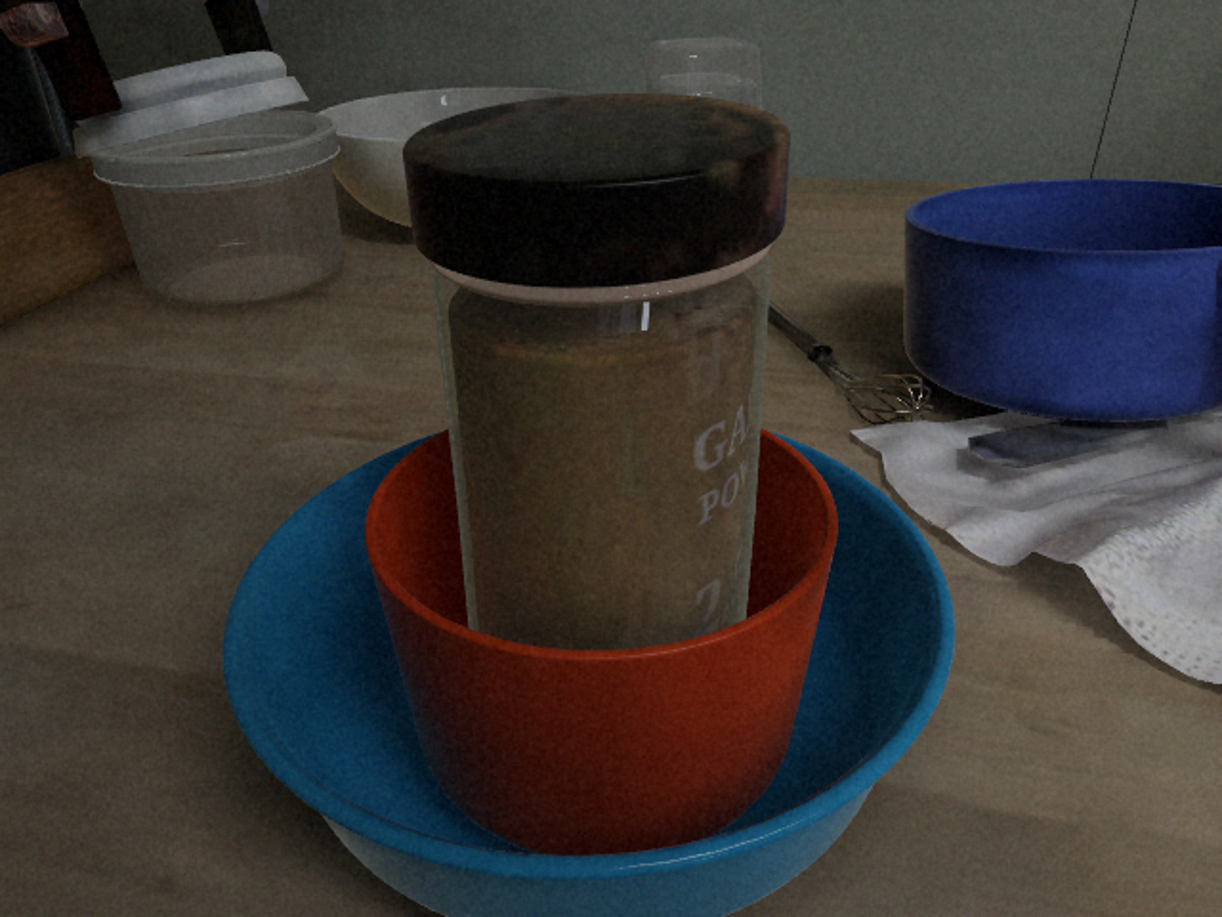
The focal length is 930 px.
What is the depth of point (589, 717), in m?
0.121
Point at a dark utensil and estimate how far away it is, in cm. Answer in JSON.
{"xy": [1033, 451], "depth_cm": 24.4}
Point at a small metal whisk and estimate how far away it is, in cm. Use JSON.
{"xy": [791, 333], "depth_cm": 33.3}
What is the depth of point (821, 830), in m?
0.124
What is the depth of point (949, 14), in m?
0.488
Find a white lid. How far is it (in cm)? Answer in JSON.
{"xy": [228, 96], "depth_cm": 34.2}
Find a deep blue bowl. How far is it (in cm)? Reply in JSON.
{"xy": [1053, 304], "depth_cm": 24.2}
